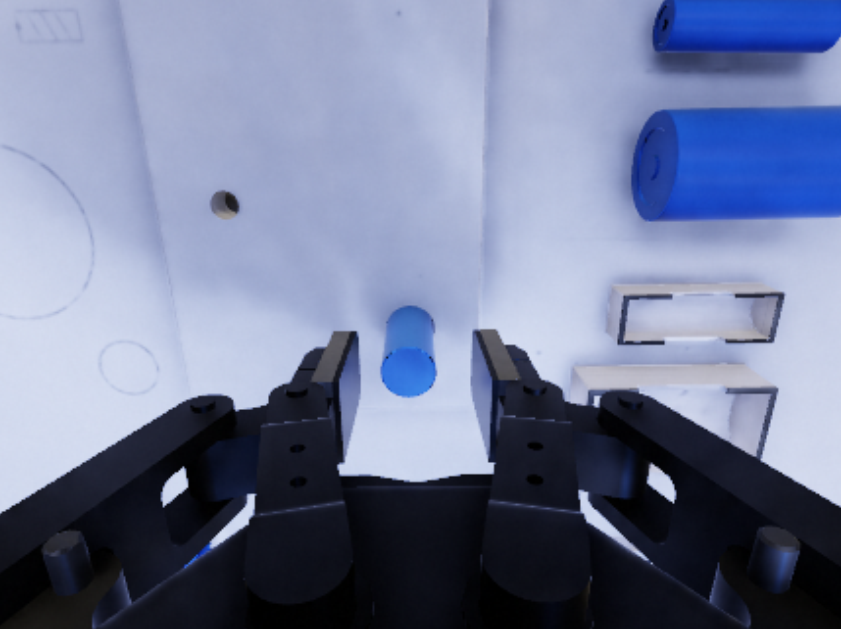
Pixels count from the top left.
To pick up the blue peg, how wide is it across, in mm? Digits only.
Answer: 15
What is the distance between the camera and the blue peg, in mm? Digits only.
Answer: 165
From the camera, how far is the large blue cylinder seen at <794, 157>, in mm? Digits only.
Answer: 147
